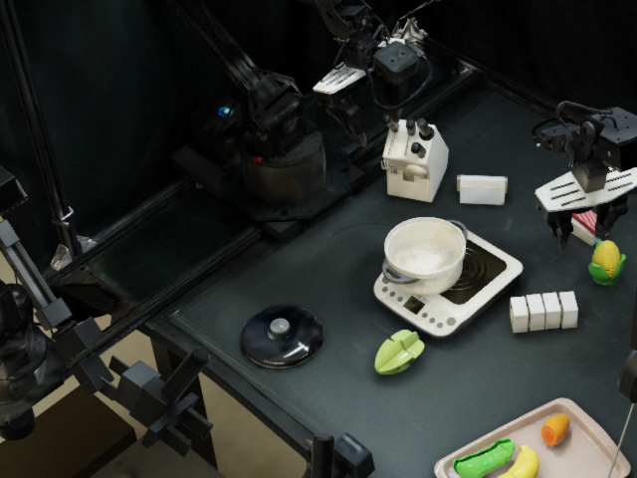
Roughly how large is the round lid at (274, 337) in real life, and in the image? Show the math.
Real size ≈ 12.1 cm
Edges: (240, 337), (324, 337)
Size in the image = 324 − 240 = 84 px
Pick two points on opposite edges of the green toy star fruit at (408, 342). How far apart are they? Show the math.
Real size ≈ 4.6 cm
Edges: (399, 330), (418, 355)
Size in the image = √((418 − 399)² + (355 − 330)²) = 31 px
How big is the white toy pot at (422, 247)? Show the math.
Real size ≈ 11.4 cm
Edges: (384, 250), (462, 261)
Size in the image = √((462 − 384)² + (261 − 250)²) = 79 px
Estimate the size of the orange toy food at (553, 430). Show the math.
Real size ≈ 4.7 cm
Edges: (543, 441), (568, 416)
Size in the image = √((568 − 543)² + (441 − 416)²) = 35 px
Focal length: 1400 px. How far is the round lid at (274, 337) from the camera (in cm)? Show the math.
Depth = focal length × real size ÷ size in the image = 1400 × 12.1 ÷ 84 = 201.7 cm
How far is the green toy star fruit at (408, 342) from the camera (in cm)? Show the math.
Depth = focal length × real size ÷ size in the image = 1400 × 4.6 ÷ 31 = 207.7 cm
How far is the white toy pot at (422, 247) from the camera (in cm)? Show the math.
Depth = focal length × real size ÷ size in the image = 1400 × 11.4 ÷ 79 = 202.0 cm
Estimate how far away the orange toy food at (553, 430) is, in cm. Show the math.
Depth = focal length × real size ÷ size in the image = 1400 × 4.7 ÷ 35 = 188.0 cm
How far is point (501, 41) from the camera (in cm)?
233.7
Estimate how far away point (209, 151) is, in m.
2.273
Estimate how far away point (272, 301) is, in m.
2.073
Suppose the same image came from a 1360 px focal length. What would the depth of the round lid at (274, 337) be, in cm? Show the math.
Depth = focal length × real size ÷ size in the image = 1360 × 12.1 ÷ 84 = 195.9 cm
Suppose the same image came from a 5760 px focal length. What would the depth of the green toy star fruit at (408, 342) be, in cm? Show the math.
Depth = focal length × real size ÷ size in the image = 5760 × 4.6 ÷ 31 = 854.7 cm
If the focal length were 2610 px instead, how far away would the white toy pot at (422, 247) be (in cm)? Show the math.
Depth = focal length × real size ÷ size in the image = 2610 × 11.4 ÷ 79 = 376.6 cm
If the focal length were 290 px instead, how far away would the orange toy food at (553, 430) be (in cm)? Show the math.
Depth = focal length × real size ÷ size in the image = 290 × 4.7 ÷ 35 = 38.9 cm
